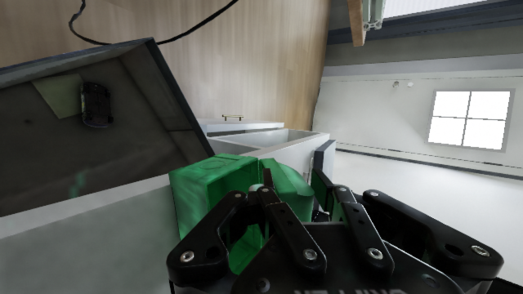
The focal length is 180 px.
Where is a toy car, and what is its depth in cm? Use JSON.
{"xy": [91, 94], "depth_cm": 26.5}
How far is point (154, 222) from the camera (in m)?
0.18
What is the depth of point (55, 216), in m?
0.12
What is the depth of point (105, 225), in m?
0.14
